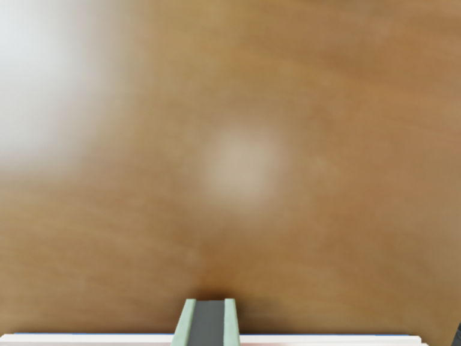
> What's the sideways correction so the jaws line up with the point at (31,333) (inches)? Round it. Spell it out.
left: four inches
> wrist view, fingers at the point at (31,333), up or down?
down
